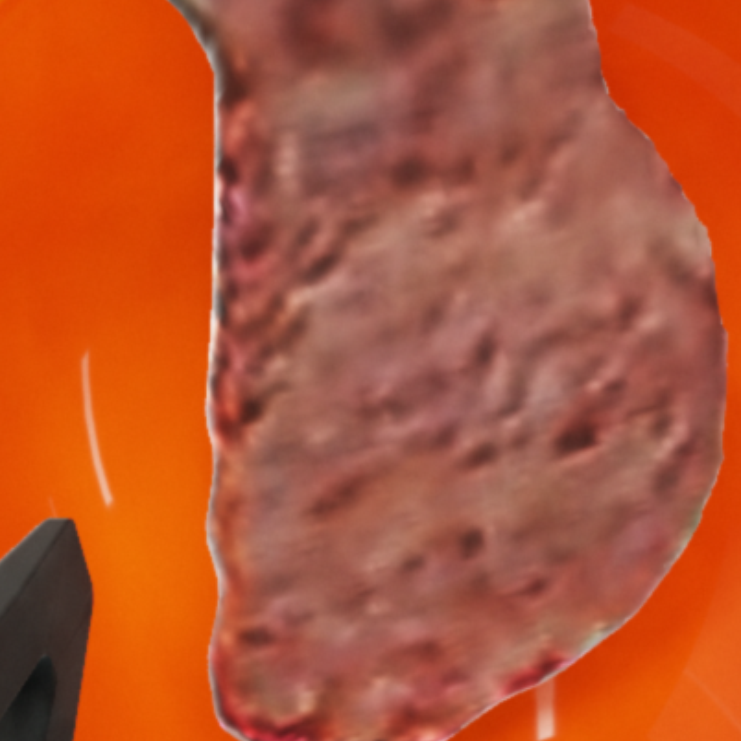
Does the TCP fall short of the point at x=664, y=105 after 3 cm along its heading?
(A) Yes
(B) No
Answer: (A)
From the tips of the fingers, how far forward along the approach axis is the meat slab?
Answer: 2.2 cm
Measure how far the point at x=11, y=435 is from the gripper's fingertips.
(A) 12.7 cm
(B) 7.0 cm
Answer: (B)
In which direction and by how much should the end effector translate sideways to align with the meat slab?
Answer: left: 0.1 cm
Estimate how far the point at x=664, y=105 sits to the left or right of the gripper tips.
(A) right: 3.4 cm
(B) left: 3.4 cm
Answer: (A)
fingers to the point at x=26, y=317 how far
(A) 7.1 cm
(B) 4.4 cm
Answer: (A)
